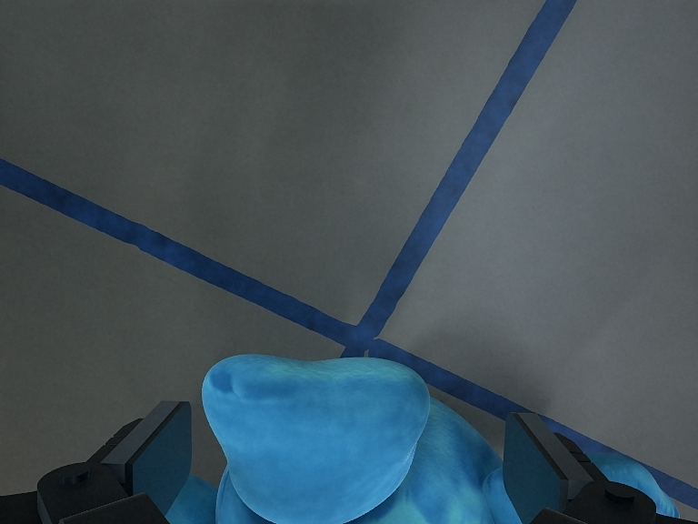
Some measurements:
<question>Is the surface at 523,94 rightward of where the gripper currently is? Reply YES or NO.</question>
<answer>YES</answer>
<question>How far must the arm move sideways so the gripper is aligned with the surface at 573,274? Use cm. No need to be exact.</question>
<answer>right: 9</answer>
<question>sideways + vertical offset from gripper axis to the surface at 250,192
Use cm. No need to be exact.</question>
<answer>left: 4, up: 7</answer>
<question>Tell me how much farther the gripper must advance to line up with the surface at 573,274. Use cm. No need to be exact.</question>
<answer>7</answer>
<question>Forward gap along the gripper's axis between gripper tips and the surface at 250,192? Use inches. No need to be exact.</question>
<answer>2</answer>
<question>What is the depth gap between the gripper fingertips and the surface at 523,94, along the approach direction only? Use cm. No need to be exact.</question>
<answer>5</answer>
